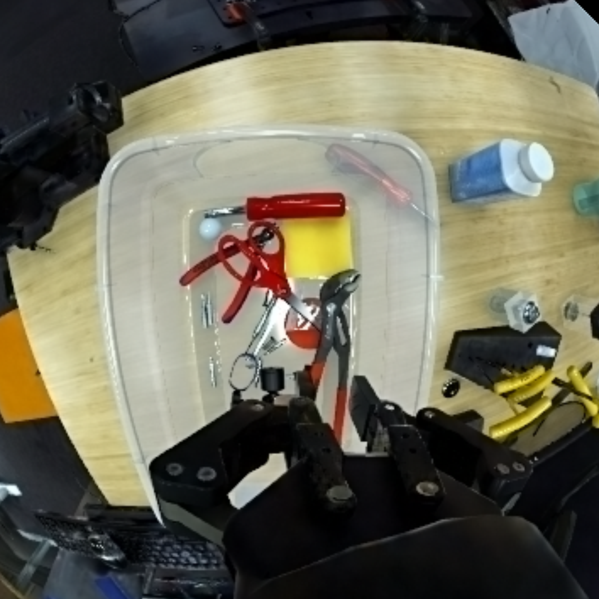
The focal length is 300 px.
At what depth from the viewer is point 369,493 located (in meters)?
0.072

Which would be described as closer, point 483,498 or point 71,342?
point 483,498

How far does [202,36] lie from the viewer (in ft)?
1.024

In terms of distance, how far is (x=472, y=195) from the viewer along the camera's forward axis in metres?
0.304

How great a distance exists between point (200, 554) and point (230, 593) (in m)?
0.379

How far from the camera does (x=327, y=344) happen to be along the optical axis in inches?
13.48

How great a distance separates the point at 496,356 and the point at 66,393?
2.124ft

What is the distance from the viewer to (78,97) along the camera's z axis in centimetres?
19.7

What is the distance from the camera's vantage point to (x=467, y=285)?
37.1cm

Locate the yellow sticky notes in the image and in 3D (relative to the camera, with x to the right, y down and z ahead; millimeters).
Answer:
(313,258), at (16, -47, 339)

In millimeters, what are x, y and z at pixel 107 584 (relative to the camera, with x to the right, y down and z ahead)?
(-486, 714, 398)

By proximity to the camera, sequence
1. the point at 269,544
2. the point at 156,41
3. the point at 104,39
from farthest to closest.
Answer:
the point at 104,39
the point at 156,41
the point at 269,544

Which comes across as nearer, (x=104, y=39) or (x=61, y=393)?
(x=61, y=393)

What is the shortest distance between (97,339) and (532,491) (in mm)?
675

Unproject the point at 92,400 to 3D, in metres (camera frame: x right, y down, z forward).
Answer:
(-0.311, 0.145, 0.358)

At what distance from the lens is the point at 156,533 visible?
0.350 m

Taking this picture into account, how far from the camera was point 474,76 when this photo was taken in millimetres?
328

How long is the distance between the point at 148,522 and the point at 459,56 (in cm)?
92.9
